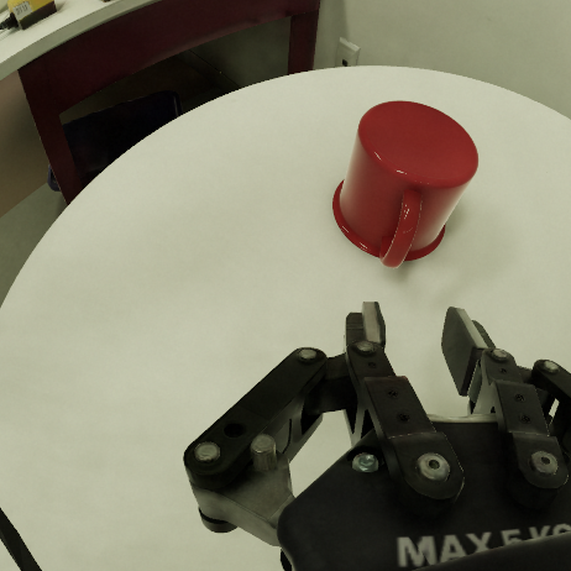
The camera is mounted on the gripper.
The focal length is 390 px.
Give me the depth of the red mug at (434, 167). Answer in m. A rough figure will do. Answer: 0.21
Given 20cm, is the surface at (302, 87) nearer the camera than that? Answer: No.
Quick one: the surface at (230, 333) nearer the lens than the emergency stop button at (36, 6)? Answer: Yes.
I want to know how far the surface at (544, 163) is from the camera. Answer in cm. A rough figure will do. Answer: 34
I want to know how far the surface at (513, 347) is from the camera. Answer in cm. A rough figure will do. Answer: 25
